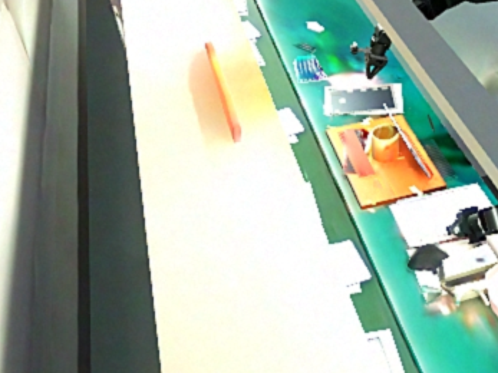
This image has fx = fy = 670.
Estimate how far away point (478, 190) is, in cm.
214.5
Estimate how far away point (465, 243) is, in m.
2.005
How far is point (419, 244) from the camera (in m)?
2.008
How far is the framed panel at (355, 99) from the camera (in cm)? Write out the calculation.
True size ≈ 25.9 cm
Edge pixels: (328, 102), (395, 96)
Size in the image = √((395 − 328)² + (102 − 96)²) = 67 px
Distance = focal length × true size / size in the image = 670 × 25.9 / 67 = 259.0 cm
